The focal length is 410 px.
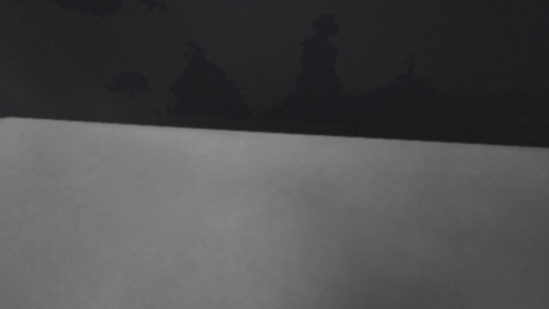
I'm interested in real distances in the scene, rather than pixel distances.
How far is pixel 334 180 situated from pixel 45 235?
179mm

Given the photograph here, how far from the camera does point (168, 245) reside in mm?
237

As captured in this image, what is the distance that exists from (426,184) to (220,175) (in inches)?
5.25

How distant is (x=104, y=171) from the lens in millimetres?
270

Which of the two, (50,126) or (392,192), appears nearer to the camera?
(392,192)

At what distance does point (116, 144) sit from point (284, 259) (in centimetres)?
14.5

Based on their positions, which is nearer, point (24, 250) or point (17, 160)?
point (24, 250)

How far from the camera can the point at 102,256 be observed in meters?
0.233

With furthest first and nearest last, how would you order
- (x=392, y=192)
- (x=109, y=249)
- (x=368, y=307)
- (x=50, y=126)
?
(x=50, y=126)
(x=392, y=192)
(x=109, y=249)
(x=368, y=307)

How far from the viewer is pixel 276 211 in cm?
25.0

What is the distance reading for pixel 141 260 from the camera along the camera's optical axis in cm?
23.2

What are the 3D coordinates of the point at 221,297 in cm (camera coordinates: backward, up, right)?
(-21.8, -7.7, -2.9)

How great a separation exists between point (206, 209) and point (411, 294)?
127 millimetres

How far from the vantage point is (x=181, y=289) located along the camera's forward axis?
22.1 centimetres

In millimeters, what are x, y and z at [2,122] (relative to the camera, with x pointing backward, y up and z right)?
(-298, 23, -200)

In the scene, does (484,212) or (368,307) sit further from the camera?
(484,212)

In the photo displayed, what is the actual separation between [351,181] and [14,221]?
0.210 m

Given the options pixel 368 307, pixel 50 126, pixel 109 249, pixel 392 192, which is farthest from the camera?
pixel 50 126

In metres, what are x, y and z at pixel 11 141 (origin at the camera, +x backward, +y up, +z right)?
(-0.287, 0.009, -0.186)

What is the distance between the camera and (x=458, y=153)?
27.5cm

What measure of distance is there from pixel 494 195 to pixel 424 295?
0.085 m

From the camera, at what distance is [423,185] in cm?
26.0

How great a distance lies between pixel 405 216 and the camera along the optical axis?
0.809 ft
